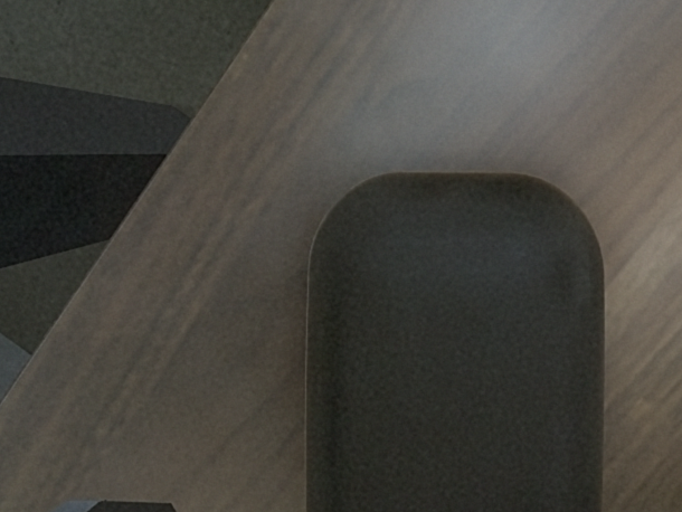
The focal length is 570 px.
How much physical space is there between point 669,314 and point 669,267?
12 mm

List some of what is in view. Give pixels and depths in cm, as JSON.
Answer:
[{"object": "black glasses case", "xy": [495, 281], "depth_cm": 10.4}]

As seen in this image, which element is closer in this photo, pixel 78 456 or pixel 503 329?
pixel 503 329

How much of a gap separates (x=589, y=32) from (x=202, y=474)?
0.496 ft

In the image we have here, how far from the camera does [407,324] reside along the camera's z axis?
10.8 centimetres

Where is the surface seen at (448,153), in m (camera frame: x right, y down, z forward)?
(0.027, -0.025, 0.138)

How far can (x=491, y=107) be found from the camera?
13.4cm

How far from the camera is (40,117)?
2.069 ft

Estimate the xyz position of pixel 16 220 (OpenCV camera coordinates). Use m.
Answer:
(-0.302, -0.036, 0.597)

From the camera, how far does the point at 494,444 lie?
0.108m

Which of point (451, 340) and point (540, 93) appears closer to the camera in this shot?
point (451, 340)

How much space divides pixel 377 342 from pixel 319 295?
15 millimetres

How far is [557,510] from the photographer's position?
0.357ft

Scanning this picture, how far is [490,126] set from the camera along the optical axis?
135 millimetres

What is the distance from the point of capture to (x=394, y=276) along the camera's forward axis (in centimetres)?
10.7

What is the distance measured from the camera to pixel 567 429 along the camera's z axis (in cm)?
10.7

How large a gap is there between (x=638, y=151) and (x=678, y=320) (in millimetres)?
44

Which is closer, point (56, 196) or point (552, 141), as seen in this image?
point (552, 141)
